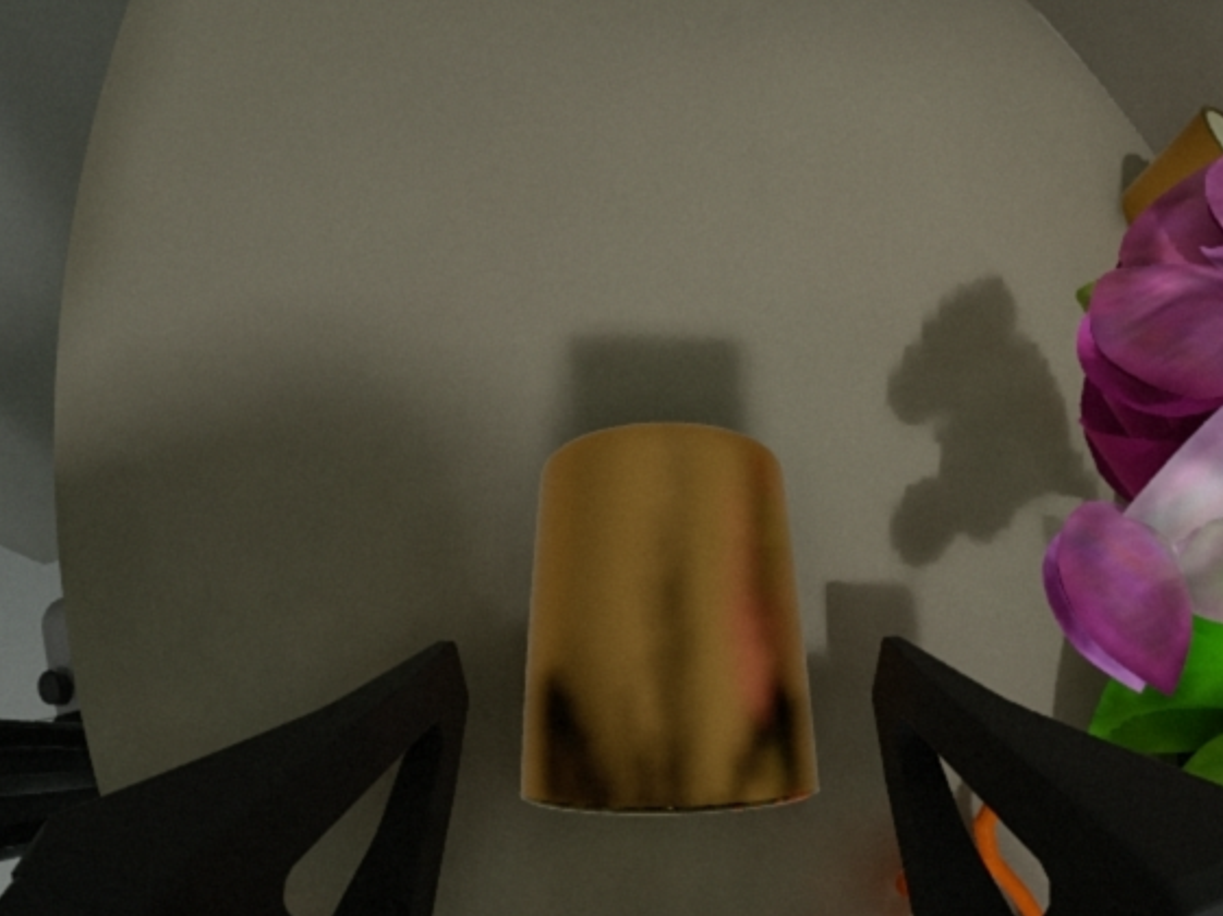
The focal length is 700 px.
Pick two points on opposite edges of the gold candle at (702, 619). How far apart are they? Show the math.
Real size ≈ 4.5 cm
Edge pixels: (530, 619), (801, 619)
Size in pixels = 801 − 530 = 271 px
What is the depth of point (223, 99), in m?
0.172
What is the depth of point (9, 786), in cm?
26.8
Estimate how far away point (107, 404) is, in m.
0.133
